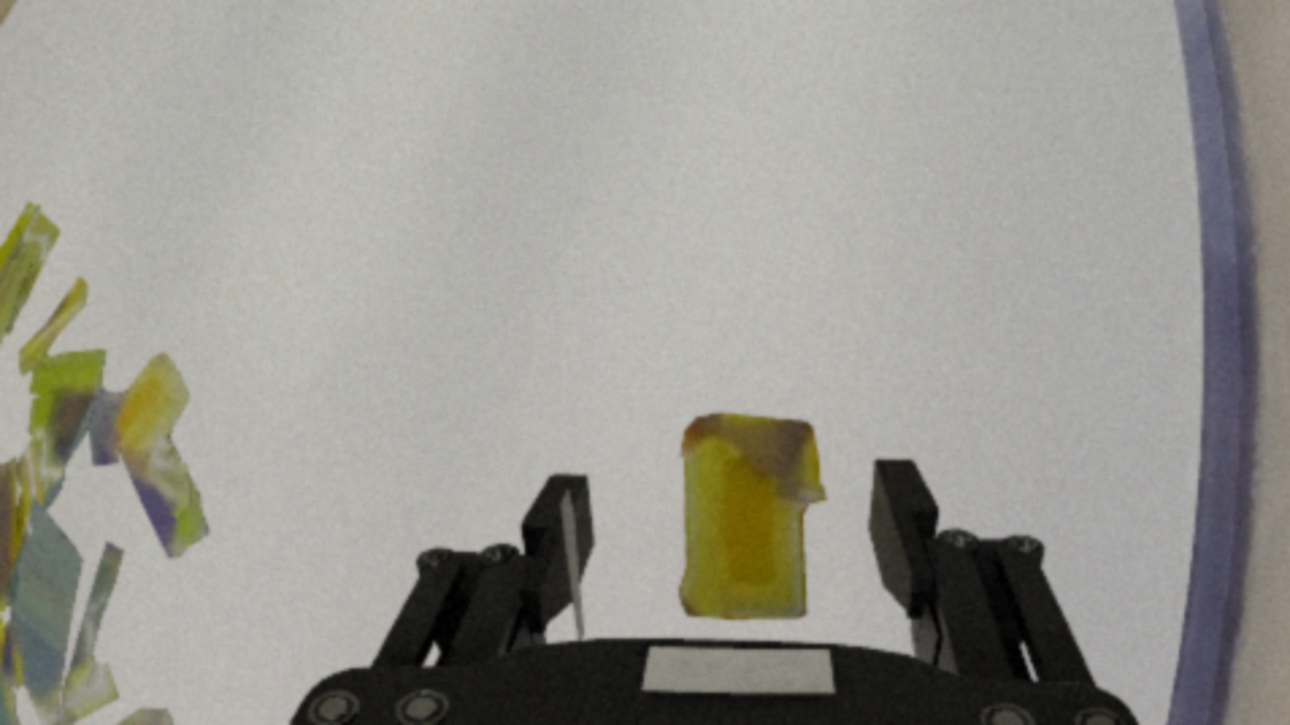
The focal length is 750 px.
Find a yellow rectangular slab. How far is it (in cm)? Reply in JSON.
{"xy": [750, 528], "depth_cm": 15.1}
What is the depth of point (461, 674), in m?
0.074
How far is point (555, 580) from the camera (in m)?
0.112
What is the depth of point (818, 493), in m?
0.152
